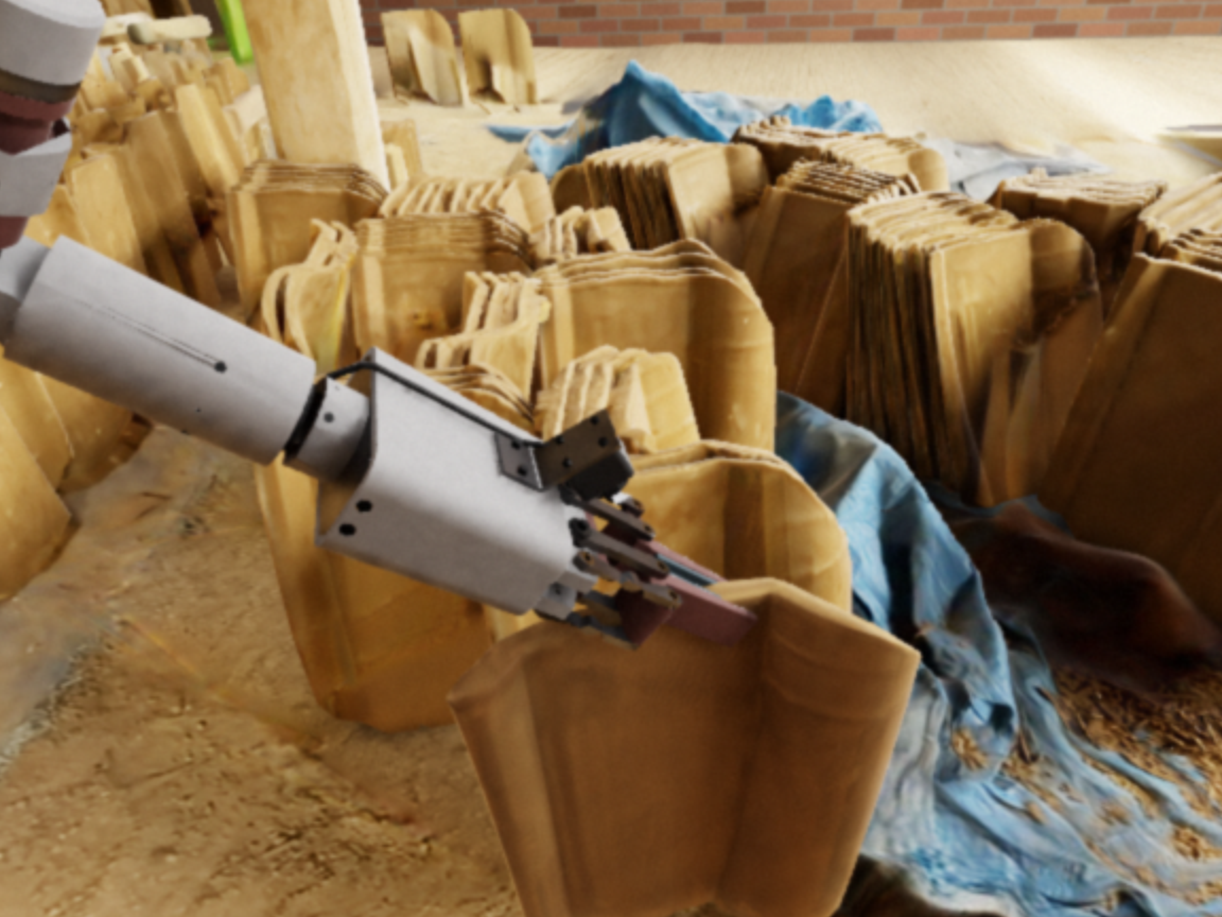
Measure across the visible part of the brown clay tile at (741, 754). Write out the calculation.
Actual size ≈ 22.4 cm
Edge pixels: (471, 762), (893, 751)
Size in the image = √((893 − 471)² + (762 − 751)²) = 422 px
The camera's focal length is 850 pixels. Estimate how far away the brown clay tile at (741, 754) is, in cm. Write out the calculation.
Depth = focal length × actual size / size in the image = 850 × 22.4 / 422 = 45.1 cm
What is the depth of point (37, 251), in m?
0.250
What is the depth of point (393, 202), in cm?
115.5
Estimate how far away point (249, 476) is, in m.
1.139
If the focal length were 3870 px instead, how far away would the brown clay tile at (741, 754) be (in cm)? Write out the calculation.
Depth = focal length × actual size / size in the image = 3870 × 22.4 / 422 = 205.4 cm
